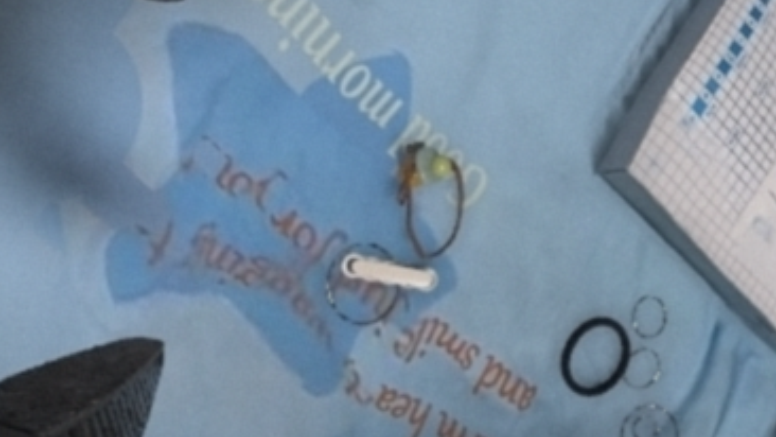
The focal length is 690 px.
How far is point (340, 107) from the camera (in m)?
0.38
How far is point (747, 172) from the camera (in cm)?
48.7
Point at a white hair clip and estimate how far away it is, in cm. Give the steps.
Pixel: (401, 270)
Edge pixels: (341, 262), (436, 281)
Size in pixels = sqrt((436 - 341)**2 + (281 - 262)**2) = 97 px
True size ~ 5.4 cm
Distance = focal length * true size / size in pixels = 690 * 5.4 / 97 = 38.4 cm
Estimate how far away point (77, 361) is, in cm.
14.9
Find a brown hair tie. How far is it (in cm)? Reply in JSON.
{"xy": [425, 162], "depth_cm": 37.4}
